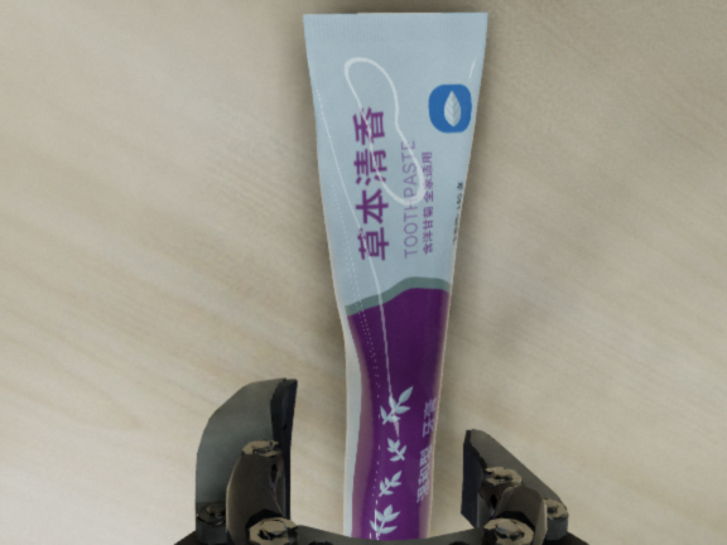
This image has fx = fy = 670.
Input: distance camera point (x=629, y=485)
(1) 0.825 m
(2) 0.236 m
(3) 0.441 m
(4) 0.126 m
Output: (2) 0.236 m
Input: Looking at this photo, what's the depth of point (x=173, y=485)?
(1) 0.236 m
(2) 0.128 m
Output: (1) 0.236 m
Input: Taking point (x=566, y=35) as the closer one, how much farther is point (x=196, y=405)?
(1) 0.086 m
(2) 0.221 m
(3) 0.053 m
(4) 0.138 m
Output: (3) 0.053 m
